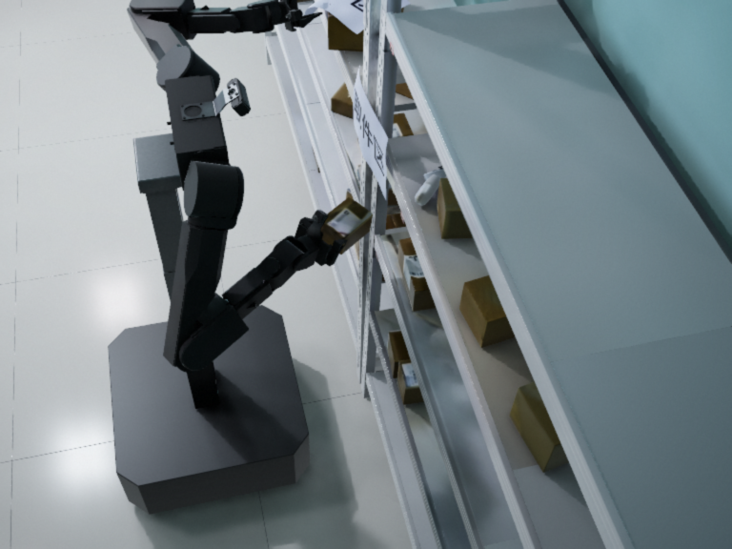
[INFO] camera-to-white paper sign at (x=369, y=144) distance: 7.1 feet.
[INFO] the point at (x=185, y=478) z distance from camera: 8.5 feet.
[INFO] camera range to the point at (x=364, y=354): 9.5 feet.
